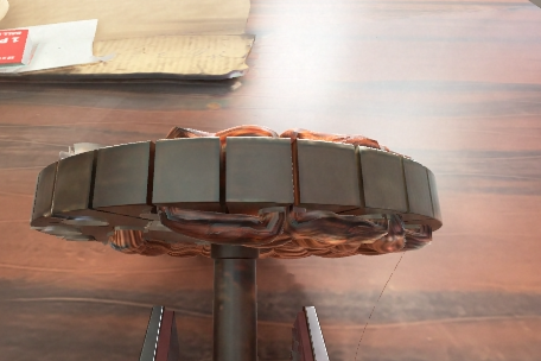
Q1. Would the hand remain short of the surface at (64, 68) following a 35 cm forward move along its axis?
Options: Yes | No
A1. No

Q2. side-to-side offset of the surface at (140, 6) from fingertips
Options: left 10.4 cm | right 10.4 cm
A2. left 10.4 cm

Q3. What advance is still needed to bring the fingertips level with the loose paper slip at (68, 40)?
Options: 19.7 cm | 28.5 cm | 13.6 cm
A3. 28.5 cm

Q4. The loose paper slip, left or right of the fingertips, and how much?
Options: left 15.2 cm | right 15.2 cm
A4. left 15.2 cm

Q5. Is the surface at (140, 6) beyond where the jaws end up after a 90 cm advance along their pointing direction?
Options: No | Yes
A5. No

Q6. L/R offset to the surface at (64, 68) from the tips?
Options: right 14.2 cm | left 14.2 cm
A6. left 14.2 cm

